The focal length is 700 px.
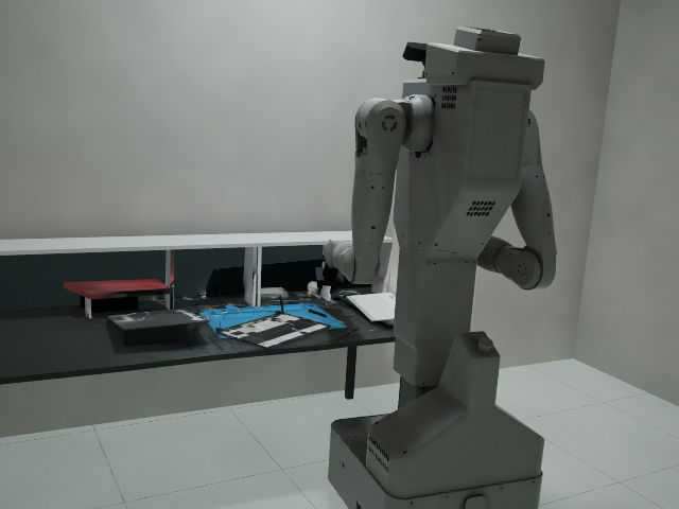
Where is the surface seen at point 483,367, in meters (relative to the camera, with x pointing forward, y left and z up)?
(1.835, -0.379, -0.298)

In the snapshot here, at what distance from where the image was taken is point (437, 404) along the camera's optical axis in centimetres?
192.7

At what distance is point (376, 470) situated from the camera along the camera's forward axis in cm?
192.1

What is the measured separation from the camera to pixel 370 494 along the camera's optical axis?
194.2 centimetres

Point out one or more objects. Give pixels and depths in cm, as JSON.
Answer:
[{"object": "white laptop panel", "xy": [383, 303], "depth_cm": 266.6}, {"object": "red slab", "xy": [122, 290], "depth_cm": 240.2}, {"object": "disassembled laptop lid", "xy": [268, 326], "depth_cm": 238.4}, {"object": "black lid cover", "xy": [159, 319], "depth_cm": 220.3}]

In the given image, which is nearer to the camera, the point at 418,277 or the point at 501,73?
the point at 501,73

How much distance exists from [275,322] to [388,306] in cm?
45.8

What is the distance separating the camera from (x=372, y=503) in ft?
6.330

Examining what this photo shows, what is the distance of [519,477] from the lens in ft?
6.434

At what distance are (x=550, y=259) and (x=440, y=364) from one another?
0.439 meters

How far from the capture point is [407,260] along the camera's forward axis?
2050 millimetres

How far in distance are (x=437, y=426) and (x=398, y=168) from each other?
76.4 cm

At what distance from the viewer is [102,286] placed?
7.961ft

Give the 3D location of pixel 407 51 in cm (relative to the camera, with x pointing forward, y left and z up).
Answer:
(204.4, -20.1, 59.6)

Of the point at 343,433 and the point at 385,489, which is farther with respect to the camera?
the point at 343,433

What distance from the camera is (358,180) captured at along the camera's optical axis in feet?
6.315

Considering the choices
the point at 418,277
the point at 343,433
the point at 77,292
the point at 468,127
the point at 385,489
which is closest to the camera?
the point at 468,127

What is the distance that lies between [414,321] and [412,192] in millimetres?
375
